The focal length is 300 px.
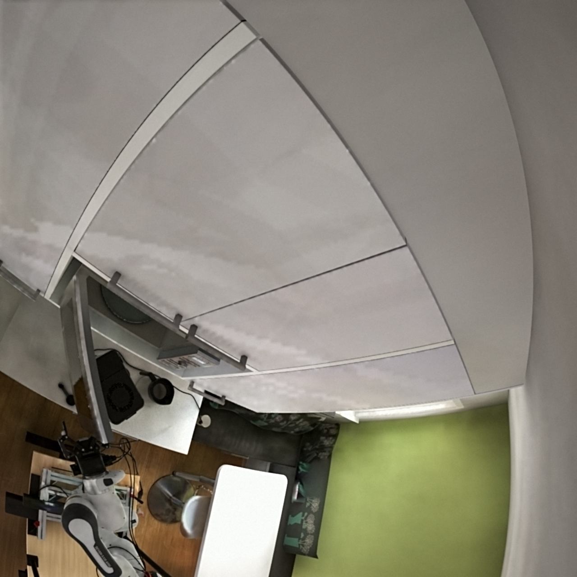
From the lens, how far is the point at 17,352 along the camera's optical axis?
0.88 m

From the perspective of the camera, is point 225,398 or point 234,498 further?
point 234,498

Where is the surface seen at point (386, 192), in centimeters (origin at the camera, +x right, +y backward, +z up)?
(10.1, -28.3, 9.9)

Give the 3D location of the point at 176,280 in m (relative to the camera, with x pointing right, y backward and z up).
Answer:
(-0.191, -0.479, 0.014)

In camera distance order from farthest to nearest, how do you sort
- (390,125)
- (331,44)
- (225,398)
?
(225,398)
(390,125)
(331,44)

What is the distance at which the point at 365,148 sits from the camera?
248mm

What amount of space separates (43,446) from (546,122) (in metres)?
2.46

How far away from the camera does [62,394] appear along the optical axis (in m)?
1.00

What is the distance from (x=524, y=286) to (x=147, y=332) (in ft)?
3.31

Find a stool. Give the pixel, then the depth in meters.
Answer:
[166,497], 1.936 meters

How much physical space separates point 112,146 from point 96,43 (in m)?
0.13

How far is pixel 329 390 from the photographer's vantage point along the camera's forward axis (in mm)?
821

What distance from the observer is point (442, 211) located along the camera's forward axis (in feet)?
0.94

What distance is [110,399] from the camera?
912mm

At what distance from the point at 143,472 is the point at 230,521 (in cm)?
85.1

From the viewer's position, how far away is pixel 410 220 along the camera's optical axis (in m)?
0.30

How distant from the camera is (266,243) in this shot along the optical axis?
14.70 inches

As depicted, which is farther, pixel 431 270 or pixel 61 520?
pixel 61 520
